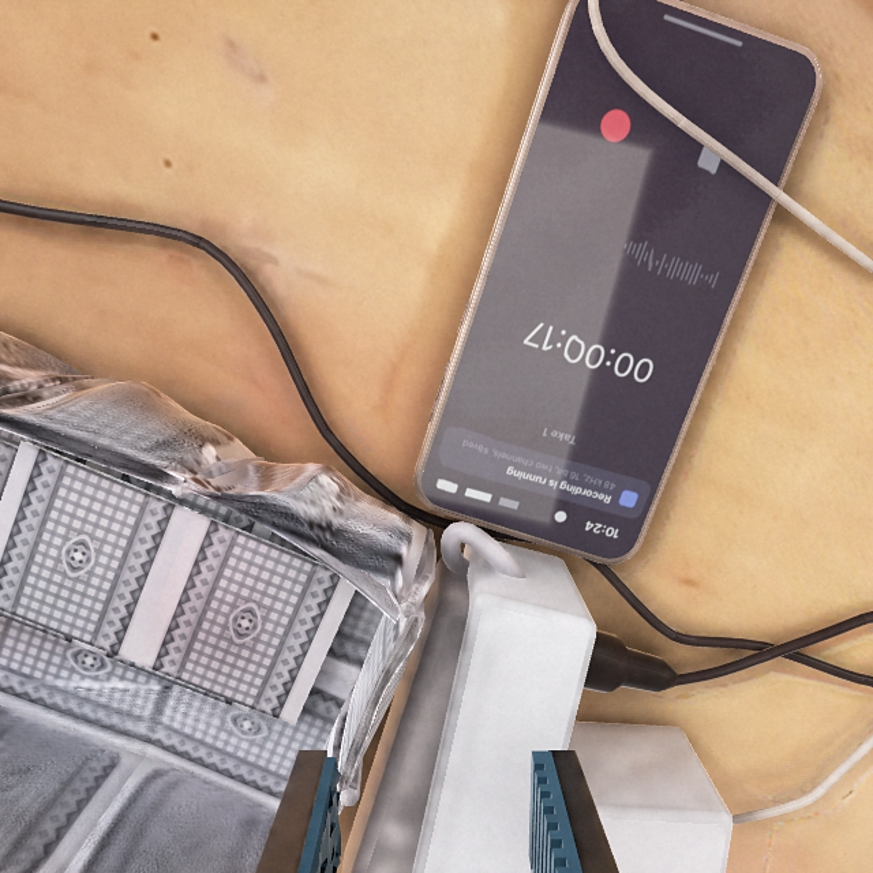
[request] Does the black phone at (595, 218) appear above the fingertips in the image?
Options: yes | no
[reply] yes
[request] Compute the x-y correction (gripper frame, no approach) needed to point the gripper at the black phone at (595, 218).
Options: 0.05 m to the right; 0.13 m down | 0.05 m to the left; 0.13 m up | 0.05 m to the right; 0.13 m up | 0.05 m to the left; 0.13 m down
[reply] 0.05 m to the right; 0.13 m up
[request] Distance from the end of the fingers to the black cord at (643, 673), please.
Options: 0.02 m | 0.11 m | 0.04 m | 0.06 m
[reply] 0.11 m
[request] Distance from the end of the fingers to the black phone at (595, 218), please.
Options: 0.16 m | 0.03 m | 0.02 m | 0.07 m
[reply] 0.16 m
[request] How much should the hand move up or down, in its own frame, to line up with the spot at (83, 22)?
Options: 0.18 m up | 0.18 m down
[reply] 0.18 m up
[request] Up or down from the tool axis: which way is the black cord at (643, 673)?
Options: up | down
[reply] down
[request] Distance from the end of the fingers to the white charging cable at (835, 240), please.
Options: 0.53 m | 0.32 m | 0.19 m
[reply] 0.19 m
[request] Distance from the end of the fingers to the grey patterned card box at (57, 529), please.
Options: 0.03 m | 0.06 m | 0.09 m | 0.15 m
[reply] 0.15 m
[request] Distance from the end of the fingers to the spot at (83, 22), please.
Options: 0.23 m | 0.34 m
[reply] 0.23 m
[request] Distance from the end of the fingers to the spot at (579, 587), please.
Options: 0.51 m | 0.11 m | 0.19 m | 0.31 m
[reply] 0.11 m
